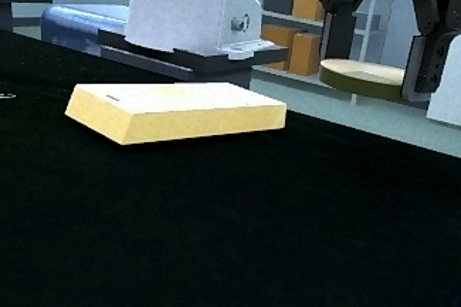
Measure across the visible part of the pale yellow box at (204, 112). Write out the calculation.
Real size ~ 16.7 cm
Endpoints: (65, 114), (285, 112)
Apparent size = sqrt((285 - 65)**2 + (114 - 112)**2) = 220 px
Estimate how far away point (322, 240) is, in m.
0.271
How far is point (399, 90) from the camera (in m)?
0.320
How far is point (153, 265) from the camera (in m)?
0.227
